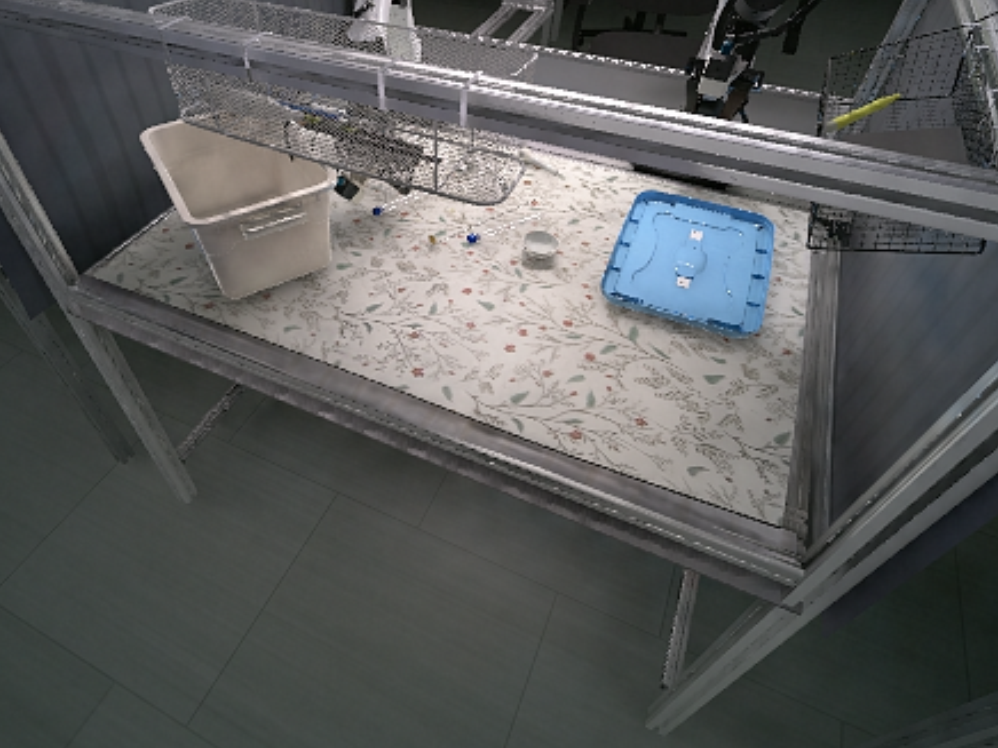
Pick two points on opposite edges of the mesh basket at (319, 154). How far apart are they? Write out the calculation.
Physical size ≈ 15.1 cm
Opposite edges: (324, 164), (350, 18)
Size in pixels = √((350 - 324)² + (164 - 18)²) = 148 px
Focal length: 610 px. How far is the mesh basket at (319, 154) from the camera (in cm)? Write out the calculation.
Distance from the camera = focal length · physical size / size in pixels = 610 · 15.1 / 148 = 62.2 cm
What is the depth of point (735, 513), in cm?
73.2
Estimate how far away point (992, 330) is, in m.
0.56
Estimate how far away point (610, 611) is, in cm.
139.2
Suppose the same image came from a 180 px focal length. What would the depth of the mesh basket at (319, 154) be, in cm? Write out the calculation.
Distance from the camera = focal length · physical size / size in pixels = 180 · 15.1 / 148 = 18.4 cm
